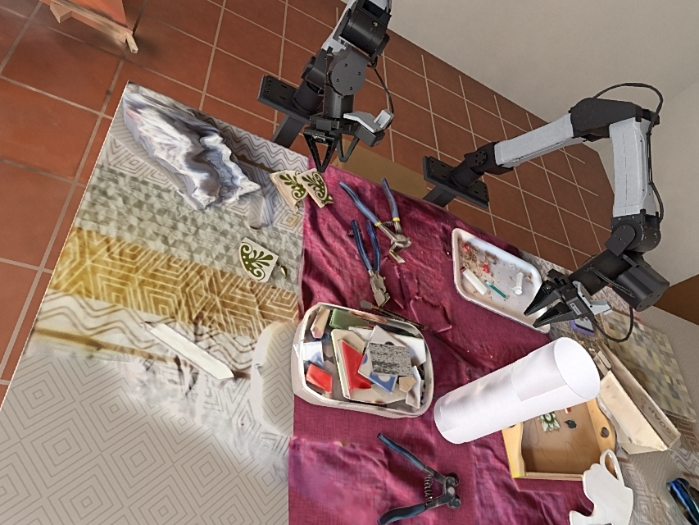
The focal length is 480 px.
Q1. ok so the wheeled tile nippers at (451,497) and point (574,447), which one is further away from the camera in this shot
A1. Depth comparison of the wheeled tile nippers at (451,497) and point (574,447): the farther is point (574,447).

Q2. Report the depth value at the crumpled white gray cloth at (199,165).
A2. In camera coordinates, the crumpled white gray cloth at (199,165) has a depth of 83.5 centimeters.

Q3. Straight-line distance, the crumpled white gray cloth at (199,165) to the white cylinder at (574,373)?
A3. The crumpled white gray cloth at (199,165) and the white cylinder at (574,373) are 69.8 centimeters apart.

Q4. Who's farther from the camera here, the white cylinder at (574,373) or point (604,510)?
A4. Of the white cylinder at (574,373) and point (604,510), the one farther from the camera is point (604,510).

Q5. Out of point (317,375) and point (364,165), which is closer in?
A5. Between point (317,375) and point (364,165), the one closer to the camera is point (317,375).

Q6. Need depth of point (633,285) from the camera.
A6. The distance between the lens and point (633,285) is 91.1 centimeters.

Q7. Now determine: point (571,122) or point (592,379), which is farther from the camera?
A7. Of point (571,122) and point (592,379), the more distant from the viewpoint is point (571,122).

